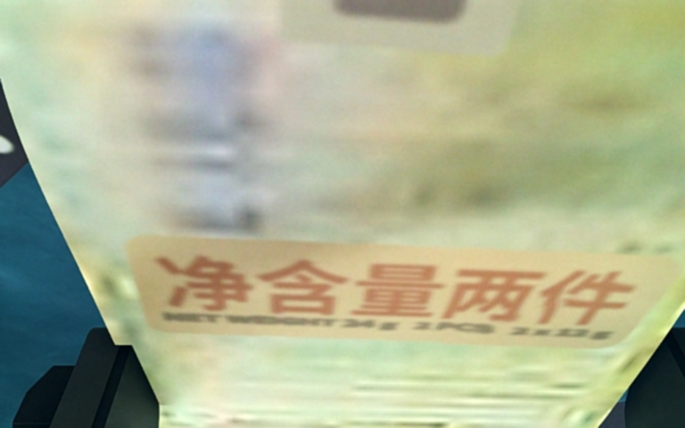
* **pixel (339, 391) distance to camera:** 115 millimetres
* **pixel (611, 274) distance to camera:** 88 millimetres
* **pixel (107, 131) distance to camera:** 70 millimetres
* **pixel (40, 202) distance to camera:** 230 millimetres
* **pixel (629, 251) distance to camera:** 85 millimetres
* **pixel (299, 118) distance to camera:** 68 millimetres
